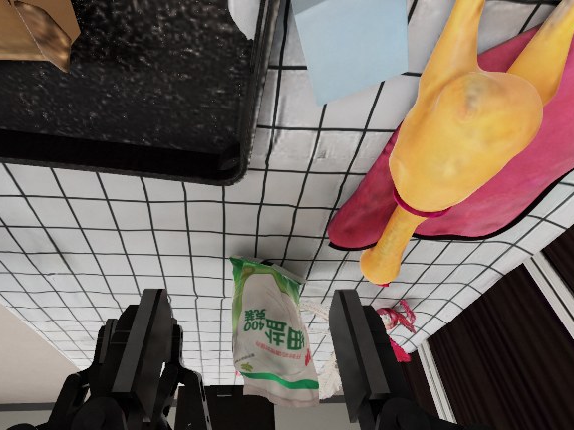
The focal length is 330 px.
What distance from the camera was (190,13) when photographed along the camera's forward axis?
7.50 inches

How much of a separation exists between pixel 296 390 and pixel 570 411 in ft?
2.045

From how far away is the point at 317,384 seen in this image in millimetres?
372

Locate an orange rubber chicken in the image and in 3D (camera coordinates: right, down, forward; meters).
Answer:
(455, 142), at (0.100, -0.044, 0.212)

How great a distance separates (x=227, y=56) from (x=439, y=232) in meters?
0.292

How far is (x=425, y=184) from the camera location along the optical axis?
9.46 inches

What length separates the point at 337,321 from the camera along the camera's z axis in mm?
120

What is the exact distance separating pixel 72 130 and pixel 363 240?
27.9 cm

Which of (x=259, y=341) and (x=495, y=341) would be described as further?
(x=495, y=341)

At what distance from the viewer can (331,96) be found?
0.629 ft

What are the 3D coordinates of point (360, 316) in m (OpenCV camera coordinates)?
(0.023, 0.033, 0.112)

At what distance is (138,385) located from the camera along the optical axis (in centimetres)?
8.7

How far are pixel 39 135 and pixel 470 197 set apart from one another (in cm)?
37.6

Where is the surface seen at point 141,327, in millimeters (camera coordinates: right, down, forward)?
(-47, 36, 100)

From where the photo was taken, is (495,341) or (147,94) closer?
(147,94)

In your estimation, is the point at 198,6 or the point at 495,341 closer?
the point at 198,6

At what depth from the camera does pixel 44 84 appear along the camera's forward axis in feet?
0.686

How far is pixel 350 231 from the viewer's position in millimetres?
340
